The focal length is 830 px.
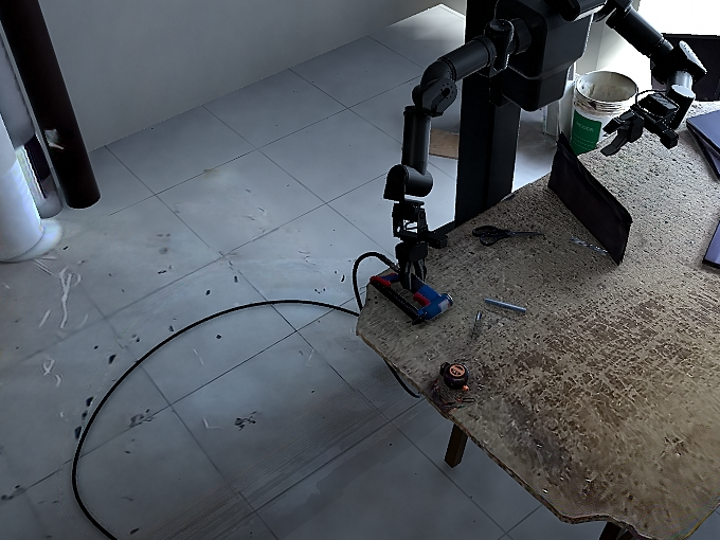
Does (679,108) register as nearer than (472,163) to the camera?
Yes

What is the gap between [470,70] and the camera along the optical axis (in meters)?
2.413

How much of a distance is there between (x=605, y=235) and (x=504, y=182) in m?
0.737

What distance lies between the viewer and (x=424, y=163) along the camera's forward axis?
7.632ft

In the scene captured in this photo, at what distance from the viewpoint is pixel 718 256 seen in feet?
8.133

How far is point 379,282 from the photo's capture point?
2.411m

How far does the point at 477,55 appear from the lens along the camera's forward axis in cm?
241.1

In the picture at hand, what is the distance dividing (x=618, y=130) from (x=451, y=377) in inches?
35.45

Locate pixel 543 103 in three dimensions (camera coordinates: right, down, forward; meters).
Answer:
(0.604, -0.548, 2.738)

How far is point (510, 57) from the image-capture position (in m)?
2.628

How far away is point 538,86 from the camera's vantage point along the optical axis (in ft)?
8.765

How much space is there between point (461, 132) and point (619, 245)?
891 mm

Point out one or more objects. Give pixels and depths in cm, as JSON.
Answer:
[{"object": "black handled scissors", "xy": [503, 233], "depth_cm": 260.2}, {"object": "blue staple gun", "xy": [430, 309], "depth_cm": 233.2}, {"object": "black tape measure", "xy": [454, 371], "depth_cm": 216.9}]

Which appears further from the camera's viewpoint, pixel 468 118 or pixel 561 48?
pixel 468 118

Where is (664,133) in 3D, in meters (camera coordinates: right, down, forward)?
(0.859, -0.384, 2.345)

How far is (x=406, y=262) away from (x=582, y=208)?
63.8cm

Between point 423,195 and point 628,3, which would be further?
point 628,3

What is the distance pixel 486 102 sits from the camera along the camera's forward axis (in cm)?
292.5
